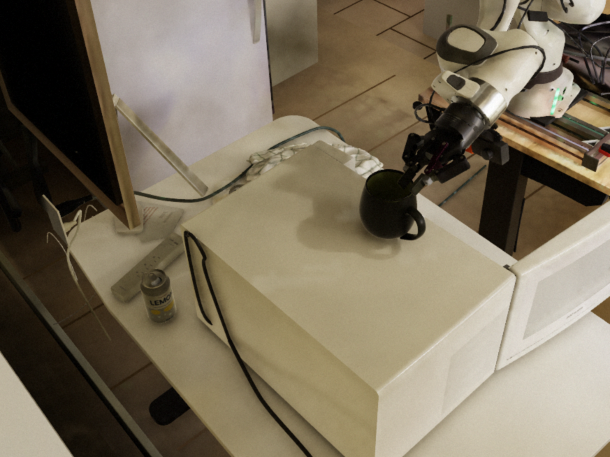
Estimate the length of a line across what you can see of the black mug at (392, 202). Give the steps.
Real size ≈ 12.8 cm
Endpoints: (392, 169), (392, 238)
Size in the image = 238 - 169 = 69 px
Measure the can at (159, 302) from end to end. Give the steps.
Real size ≈ 12.6 cm
Endpoints: (151, 269), (164, 322)
Size in the image = √((164 - 151)² + (322 - 269)²) = 55 px
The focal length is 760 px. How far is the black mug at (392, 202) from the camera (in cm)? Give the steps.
Distance = focal length × real size / size in the image = 760 × 12.8 / 69 = 141.0 cm
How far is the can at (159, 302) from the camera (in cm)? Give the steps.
Distance = focal length × real size / size in the image = 760 × 12.6 / 55 = 174.1 cm
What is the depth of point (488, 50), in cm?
136.0
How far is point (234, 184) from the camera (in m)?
2.03
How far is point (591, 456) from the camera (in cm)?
140.5
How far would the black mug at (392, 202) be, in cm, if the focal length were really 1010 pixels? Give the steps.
Distance = focal length × real size / size in the image = 1010 × 12.8 / 69 = 187.4 cm
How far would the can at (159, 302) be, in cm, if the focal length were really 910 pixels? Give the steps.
Distance = focal length × real size / size in the image = 910 × 12.6 / 55 = 208.5 cm
